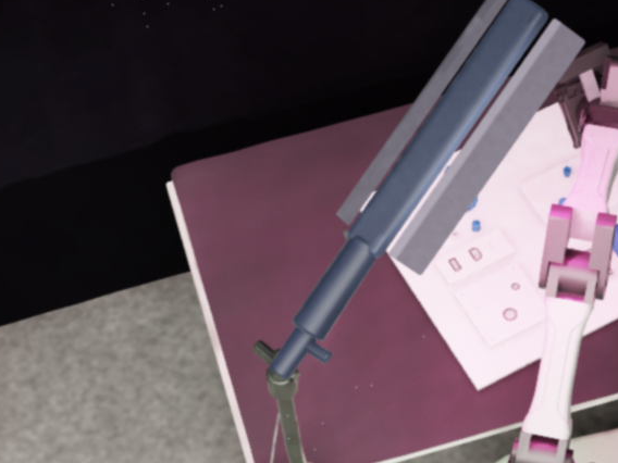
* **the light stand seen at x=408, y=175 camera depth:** 2.6 m
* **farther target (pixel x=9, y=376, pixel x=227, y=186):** Pixel x=9, y=376
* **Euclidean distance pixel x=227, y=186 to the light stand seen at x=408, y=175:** 0.8 m
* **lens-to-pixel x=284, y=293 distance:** 3.2 m
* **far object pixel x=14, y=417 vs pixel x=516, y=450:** Pixel x=14, y=417
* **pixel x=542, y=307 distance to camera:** 3.1 m
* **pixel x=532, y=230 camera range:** 3.2 m
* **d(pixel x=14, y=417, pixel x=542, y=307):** 1.4 m
